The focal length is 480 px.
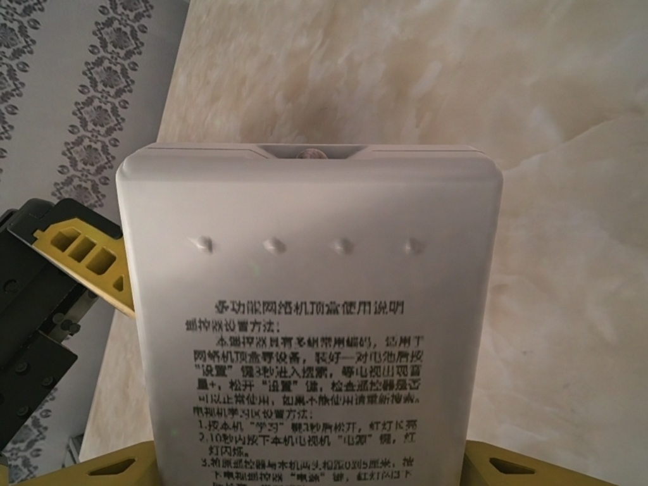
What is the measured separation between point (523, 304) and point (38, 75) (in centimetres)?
69.6

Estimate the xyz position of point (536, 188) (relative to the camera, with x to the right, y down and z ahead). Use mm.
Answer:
(100, -26, 226)

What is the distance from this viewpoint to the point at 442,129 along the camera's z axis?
278 mm

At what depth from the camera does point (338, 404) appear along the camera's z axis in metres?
0.07

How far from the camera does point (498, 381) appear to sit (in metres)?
0.22

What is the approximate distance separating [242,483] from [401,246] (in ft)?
0.14

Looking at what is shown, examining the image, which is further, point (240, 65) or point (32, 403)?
point (240, 65)

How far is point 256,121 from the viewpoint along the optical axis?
46.1 centimetres

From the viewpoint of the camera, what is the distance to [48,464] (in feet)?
2.37

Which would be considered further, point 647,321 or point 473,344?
point 647,321

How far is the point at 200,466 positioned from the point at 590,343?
0.18 metres

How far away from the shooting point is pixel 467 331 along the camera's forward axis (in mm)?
64

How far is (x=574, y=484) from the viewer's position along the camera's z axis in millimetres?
68

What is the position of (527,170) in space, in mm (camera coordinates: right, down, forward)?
(98, -35, 231)

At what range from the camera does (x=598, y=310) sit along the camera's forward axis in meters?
0.20

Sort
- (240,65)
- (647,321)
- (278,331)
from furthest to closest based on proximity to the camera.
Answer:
(240,65), (647,321), (278,331)
